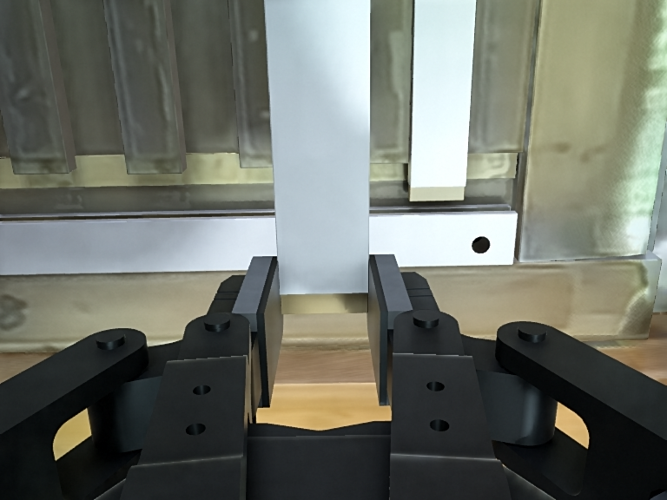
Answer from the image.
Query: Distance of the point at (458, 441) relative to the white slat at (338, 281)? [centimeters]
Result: 8.1
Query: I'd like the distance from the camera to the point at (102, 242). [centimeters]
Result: 25.4
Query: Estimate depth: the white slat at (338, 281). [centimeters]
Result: 15.2
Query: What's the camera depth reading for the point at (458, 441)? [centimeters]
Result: 7.3
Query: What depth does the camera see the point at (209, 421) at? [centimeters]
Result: 7.8
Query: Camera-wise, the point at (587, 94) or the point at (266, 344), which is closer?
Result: point at (266, 344)
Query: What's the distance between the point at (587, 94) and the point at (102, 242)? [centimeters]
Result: 20.4
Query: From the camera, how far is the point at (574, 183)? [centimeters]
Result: 25.0
